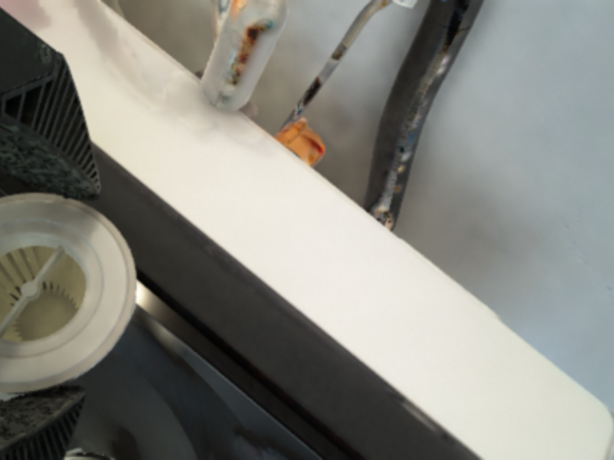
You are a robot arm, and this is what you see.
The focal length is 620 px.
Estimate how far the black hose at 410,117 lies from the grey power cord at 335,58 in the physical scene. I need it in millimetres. Approximately 107 mm.
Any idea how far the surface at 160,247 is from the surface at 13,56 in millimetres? The distance is about 223 mm.
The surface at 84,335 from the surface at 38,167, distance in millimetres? I'd say 51 mm.
